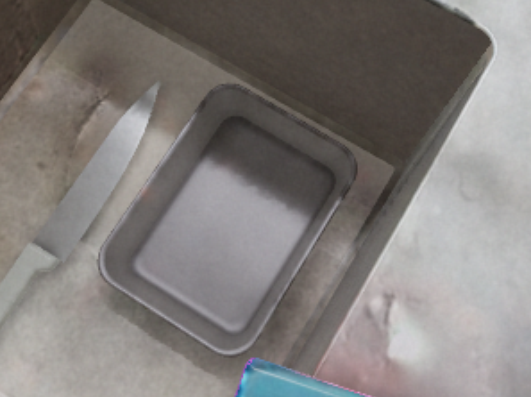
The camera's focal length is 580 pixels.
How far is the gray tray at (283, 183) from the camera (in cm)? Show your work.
Real span ≈ 24.7 cm
Edges: (162, 319), (293, 114)
Span in pixels = sqrt((293 - 162)^2 + (319 - 114)^2) = 243 px
Depth = focal length * real span / span in pixels = 580 * 24.7 / 243 = 59.0 cm
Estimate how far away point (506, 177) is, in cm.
34.9
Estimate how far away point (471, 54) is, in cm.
40.1
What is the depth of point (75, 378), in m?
0.61
